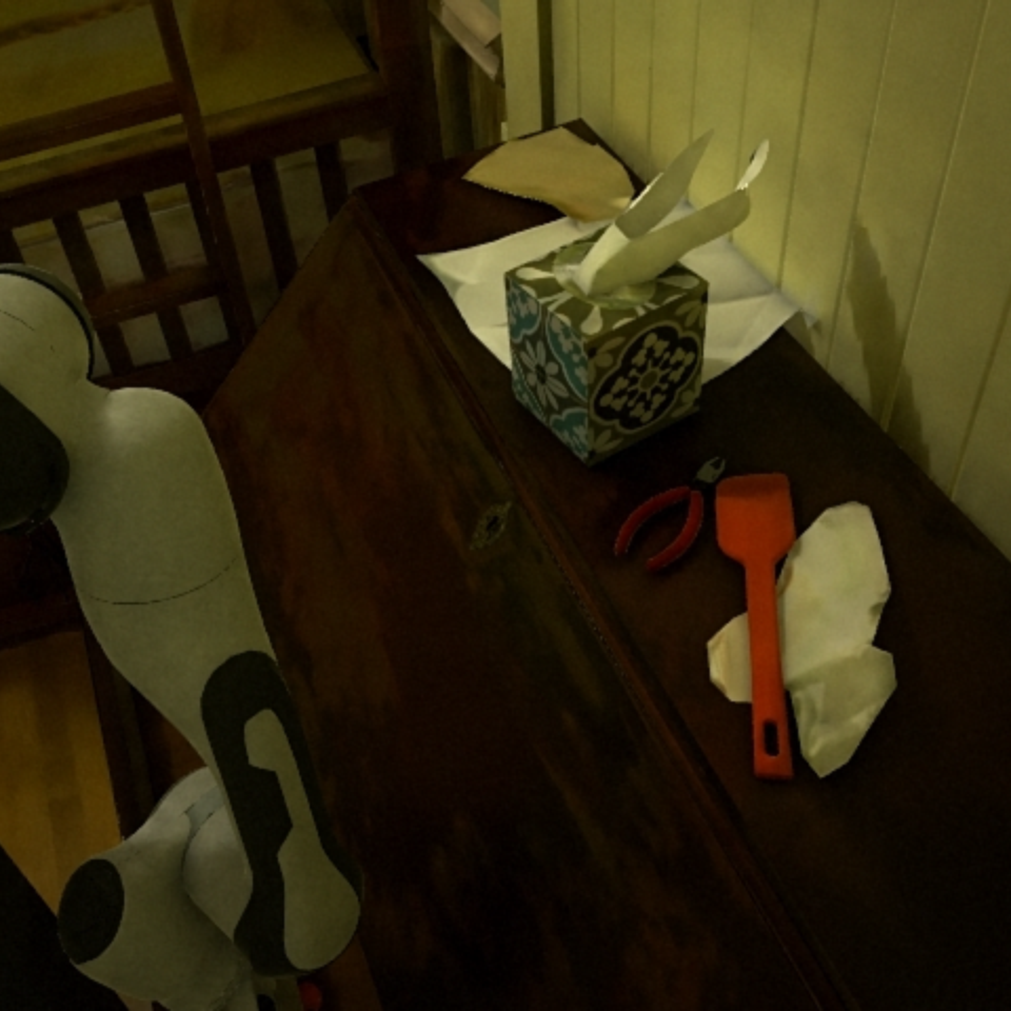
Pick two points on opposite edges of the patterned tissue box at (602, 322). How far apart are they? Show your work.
True size ≈ 16.7 cm
Edges: (564, 245), (657, 431)
Size in pixels = √((657 − 564)² + (431 − 245)²) = 208 px
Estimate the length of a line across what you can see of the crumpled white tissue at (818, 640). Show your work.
True size ≈ 6.3 cm
Edges: (779, 643), (873, 636)
Size in pixels = √((873 − 779)² + (643 − 636)²) = 94 px
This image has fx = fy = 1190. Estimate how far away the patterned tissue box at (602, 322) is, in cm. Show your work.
Depth = focal length × true size / size in pixels = 1190 × 16.7 / 208 = 95.5 cm
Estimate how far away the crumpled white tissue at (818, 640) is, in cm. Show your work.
Depth = focal length × true size / size in pixels = 1190 × 6.3 / 94 = 79.8 cm
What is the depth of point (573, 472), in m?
0.953
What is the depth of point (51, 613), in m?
2.264
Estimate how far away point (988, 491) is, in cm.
86.9
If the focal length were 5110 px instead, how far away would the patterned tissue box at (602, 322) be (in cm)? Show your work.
Depth = focal length × true size / size in pixels = 5110 × 16.7 / 208 = 410.3 cm
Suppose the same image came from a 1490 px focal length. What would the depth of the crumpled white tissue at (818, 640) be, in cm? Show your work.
Depth = focal length × true size / size in pixels = 1490 × 6.3 / 94 = 99.9 cm
